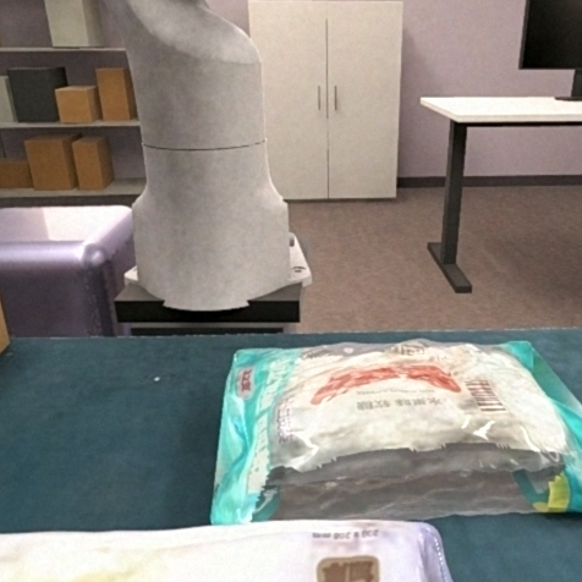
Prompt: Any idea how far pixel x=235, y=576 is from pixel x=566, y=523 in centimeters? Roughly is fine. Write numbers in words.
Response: twenty-one centimetres

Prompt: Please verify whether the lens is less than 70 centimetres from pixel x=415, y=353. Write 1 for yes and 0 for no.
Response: 1

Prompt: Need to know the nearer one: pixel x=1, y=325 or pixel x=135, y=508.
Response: pixel x=135, y=508

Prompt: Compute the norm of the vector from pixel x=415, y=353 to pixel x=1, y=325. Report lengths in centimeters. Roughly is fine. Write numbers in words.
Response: thirty-five centimetres

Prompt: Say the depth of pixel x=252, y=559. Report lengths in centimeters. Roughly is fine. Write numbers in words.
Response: eighteen centimetres

